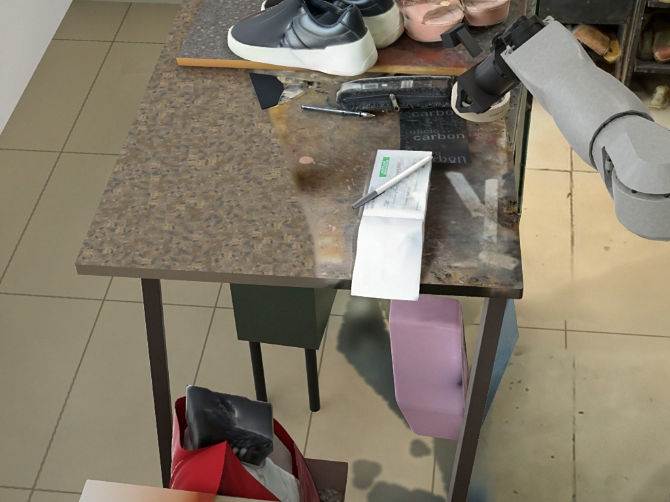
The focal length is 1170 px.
[INFO] range to the black zipper pouch at 411,95: 6.6 feet.
[INFO] range to the white pen at 381,188: 6.1 feet.
[INFO] range to the surface at 621,321: 10.4 feet.
[INFO] range to the open white receipt book at 399,267: 5.7 feet.
[INFO] range to the surface at 209,227: 6.0 feet.
